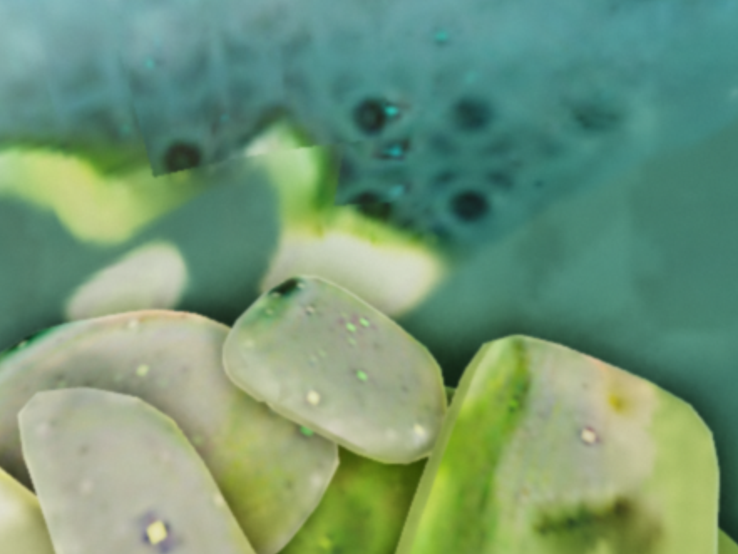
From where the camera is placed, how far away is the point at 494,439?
3.20 inches

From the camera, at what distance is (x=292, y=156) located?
100 mm

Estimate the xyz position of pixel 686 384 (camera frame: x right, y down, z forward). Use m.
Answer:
(0.056, 0.019, 0.098)

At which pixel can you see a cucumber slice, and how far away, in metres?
(362, 389), 0.082 metres

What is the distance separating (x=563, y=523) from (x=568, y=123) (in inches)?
2.58

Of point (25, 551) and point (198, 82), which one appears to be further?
point (198, 82)

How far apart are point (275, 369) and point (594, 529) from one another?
0.050m

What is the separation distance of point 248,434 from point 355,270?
42 mm

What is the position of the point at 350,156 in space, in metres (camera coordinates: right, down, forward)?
(-0.004, -0.024, 0.101)

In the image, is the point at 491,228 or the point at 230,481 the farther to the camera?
the point at 491,228

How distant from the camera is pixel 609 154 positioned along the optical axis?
0.312 feet

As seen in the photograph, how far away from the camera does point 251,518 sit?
0.073 meters

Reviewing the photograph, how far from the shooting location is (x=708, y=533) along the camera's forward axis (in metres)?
0.078

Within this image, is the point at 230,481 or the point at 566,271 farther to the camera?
the point at 566,271

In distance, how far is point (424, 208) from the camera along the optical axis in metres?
0.105

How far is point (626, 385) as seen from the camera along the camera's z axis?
0.091 meters

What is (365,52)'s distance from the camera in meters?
0.094
